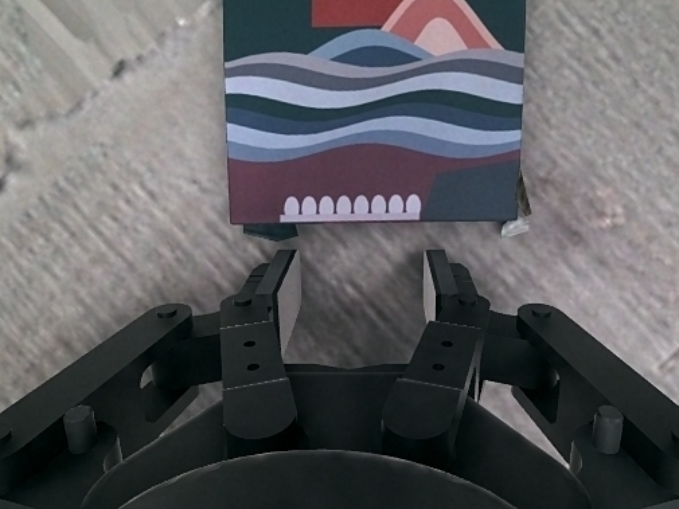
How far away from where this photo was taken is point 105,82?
19.5cm

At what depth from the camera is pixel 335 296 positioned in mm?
199

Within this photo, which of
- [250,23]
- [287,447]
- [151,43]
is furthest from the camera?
[151,43]

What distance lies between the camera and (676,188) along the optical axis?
18.3 cm

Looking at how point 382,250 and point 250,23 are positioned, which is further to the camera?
point 382,250

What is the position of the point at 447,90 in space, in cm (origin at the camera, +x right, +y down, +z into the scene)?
(3.5, -5.4, 17.0)

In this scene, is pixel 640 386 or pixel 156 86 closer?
pixel 640 386

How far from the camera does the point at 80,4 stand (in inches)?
7.53

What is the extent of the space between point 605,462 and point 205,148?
0.16 meters

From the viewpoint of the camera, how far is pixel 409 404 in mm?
96

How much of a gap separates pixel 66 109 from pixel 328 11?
0.10 m

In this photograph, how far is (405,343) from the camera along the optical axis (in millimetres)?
199

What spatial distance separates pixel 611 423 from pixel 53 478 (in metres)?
0.10

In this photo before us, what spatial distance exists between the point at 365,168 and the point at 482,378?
7.4 cm

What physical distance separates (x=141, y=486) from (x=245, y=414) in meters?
0.02

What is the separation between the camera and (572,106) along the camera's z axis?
18.2 cm

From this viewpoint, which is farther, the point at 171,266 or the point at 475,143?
the point at 171,266

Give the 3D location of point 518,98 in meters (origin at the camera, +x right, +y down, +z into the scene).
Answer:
(0.059, -0.051, 0.169)

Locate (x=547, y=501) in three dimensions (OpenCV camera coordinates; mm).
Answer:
(33, 38, 86)

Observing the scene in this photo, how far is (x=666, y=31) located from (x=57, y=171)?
0.22 meters

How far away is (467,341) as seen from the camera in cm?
11.8

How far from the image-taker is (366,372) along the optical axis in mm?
120

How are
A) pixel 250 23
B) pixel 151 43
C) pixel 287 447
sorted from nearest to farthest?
pixel 287 447 → pixel 250 23 → pixel 151 43
